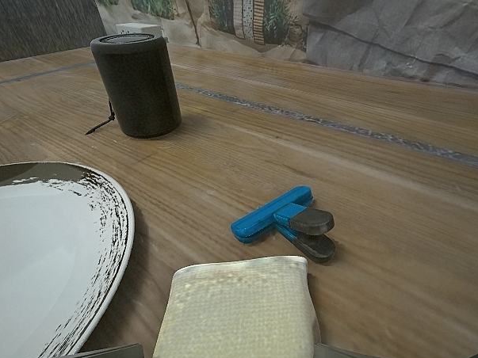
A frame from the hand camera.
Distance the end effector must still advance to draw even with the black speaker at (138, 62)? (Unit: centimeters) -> 20.8 centimeters
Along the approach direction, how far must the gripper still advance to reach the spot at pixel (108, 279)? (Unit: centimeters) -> 4.9 centimeters
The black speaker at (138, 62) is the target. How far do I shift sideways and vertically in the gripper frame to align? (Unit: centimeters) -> left: 11.0 centimeters and up: 15.5 centimeters
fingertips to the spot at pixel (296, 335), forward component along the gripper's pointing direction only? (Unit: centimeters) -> 1.0 centimeters
